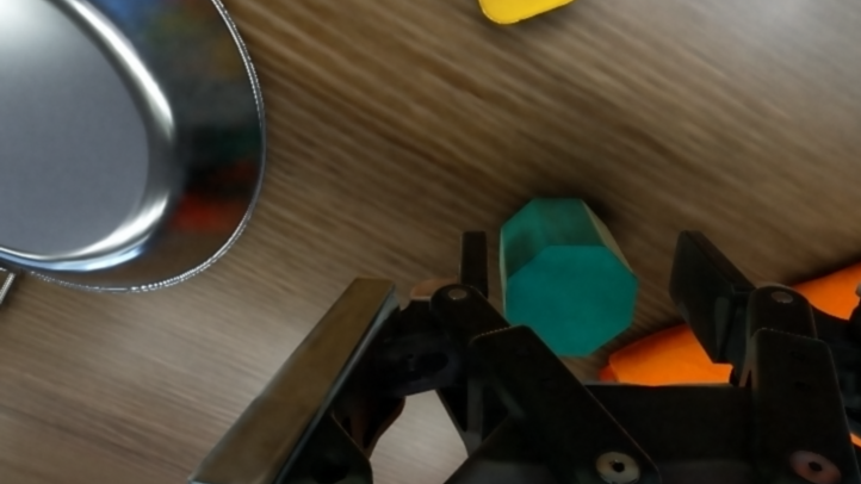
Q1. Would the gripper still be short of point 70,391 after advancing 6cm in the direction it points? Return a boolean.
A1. False

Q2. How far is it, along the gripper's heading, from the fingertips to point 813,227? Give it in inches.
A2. 1.0in.

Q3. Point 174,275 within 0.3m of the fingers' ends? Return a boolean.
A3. True

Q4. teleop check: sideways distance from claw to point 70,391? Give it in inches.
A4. 8.0in left.

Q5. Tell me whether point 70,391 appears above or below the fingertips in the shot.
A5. Below.

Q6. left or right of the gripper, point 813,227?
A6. Right.

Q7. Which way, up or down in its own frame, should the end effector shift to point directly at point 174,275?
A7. Down.

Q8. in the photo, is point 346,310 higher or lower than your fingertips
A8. Lower.

